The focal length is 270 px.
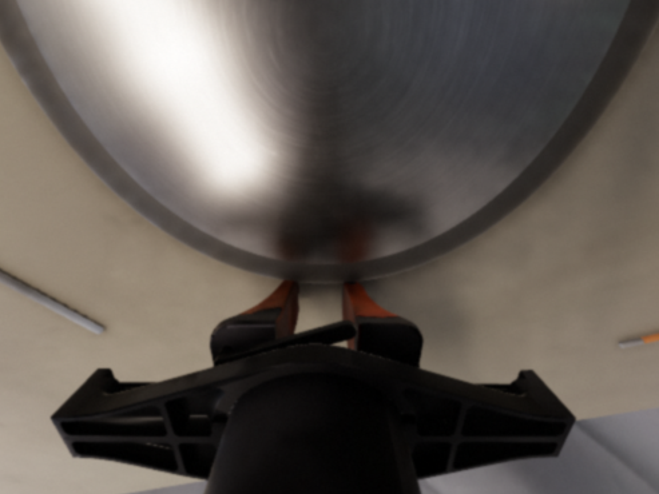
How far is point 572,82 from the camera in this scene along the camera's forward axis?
0.102 meters

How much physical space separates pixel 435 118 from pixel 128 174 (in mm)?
131

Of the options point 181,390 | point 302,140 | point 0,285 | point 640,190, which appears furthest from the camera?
point 0,285

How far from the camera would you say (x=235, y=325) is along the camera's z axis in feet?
0.317

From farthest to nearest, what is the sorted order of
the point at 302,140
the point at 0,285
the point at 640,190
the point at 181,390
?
1. the point at 0,285
2. the point at 640,190
3. the point at 302,140
4. the point at 181,390

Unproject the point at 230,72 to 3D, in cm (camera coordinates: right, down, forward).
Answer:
(-3.6, -6.3, 9.9)

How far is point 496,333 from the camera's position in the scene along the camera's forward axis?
204 mm

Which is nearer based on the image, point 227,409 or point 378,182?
point 227,409

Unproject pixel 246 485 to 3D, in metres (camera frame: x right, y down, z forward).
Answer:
(-0.017, 0.049, 0.055)

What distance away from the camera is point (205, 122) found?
0.353 ft

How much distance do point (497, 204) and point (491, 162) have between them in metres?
0.022

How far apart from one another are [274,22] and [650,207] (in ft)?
0.681

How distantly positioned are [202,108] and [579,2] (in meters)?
0.133

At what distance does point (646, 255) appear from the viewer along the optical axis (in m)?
0.167

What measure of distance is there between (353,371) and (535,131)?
0.117 metres

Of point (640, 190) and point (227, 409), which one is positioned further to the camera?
point (640, 190)

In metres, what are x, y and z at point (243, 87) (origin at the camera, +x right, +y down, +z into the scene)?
(-0.032, -0.059, 0.102)

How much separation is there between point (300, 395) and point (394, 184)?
0.092 meters

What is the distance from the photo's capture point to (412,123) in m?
0.109

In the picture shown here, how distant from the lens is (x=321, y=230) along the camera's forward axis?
0.135 metres

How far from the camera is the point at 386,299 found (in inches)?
7.28

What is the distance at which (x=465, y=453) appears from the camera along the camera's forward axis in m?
0.097

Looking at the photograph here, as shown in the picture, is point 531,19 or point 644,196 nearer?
point 531,19
